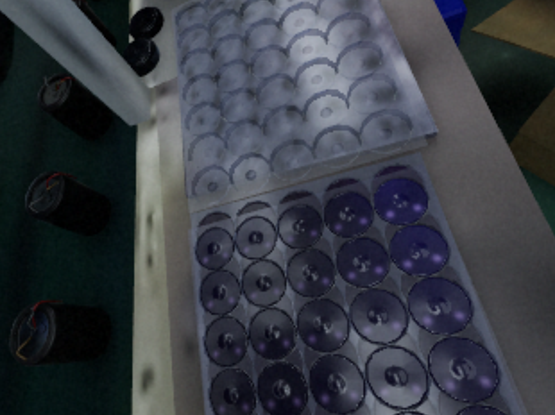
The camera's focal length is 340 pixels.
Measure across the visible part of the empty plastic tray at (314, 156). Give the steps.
Physical size: about 24.5 cm
Edge pixels: (179, 100), (384, 41)
Size in pixels = sqrt((384 - 179)^2 + (100 - 41)^2) = 213 px
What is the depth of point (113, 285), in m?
0.429
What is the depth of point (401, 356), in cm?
26.3
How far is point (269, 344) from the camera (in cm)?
30.3
